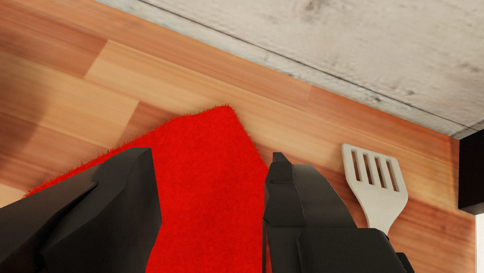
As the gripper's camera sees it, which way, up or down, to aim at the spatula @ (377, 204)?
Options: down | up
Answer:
down
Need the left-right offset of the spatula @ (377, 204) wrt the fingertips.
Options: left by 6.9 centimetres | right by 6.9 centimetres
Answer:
right by 6.9 centimetres
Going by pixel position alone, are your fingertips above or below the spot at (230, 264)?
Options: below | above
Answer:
above
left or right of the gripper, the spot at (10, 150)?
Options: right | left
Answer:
left
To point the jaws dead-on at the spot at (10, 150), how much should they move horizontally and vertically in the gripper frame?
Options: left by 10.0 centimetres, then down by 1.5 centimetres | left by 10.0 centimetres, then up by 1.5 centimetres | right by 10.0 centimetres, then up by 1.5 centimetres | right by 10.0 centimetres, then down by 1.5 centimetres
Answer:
left by 10.0 centimetres, then down by 1.5 centimetres
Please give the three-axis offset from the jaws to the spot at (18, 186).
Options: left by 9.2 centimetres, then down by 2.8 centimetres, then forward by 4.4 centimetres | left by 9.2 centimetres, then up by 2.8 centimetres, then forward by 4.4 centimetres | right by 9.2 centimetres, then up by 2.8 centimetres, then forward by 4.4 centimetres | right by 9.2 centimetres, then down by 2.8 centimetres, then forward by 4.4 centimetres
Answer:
left by 9.2 centimetres, then down by 2.8 centimetres, then forward by 4.4 centimetres
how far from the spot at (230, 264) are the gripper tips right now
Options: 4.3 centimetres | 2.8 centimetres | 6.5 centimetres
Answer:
6.5 centimetres
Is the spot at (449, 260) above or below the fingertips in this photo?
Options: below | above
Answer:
below
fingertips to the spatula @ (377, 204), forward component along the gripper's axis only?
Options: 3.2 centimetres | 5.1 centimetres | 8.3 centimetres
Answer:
5.1 centimetres
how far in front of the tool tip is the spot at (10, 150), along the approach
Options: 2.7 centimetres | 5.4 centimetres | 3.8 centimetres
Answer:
5.4 centimetres
